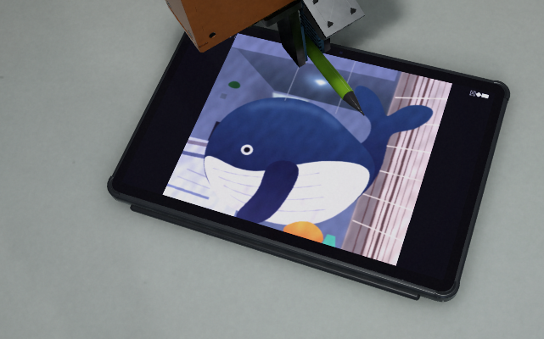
[INFO] camera depth of the spot at pixel (30,38): 0.60m
[INFO] the spot at pixel (219,2)-the spot at pixel (508,198) closer to camera: the spot at pixel (219,2)
[INFO] 3D dist the green writing utensil located at (332,77) to the spot at pixel (219,2): 0.12m
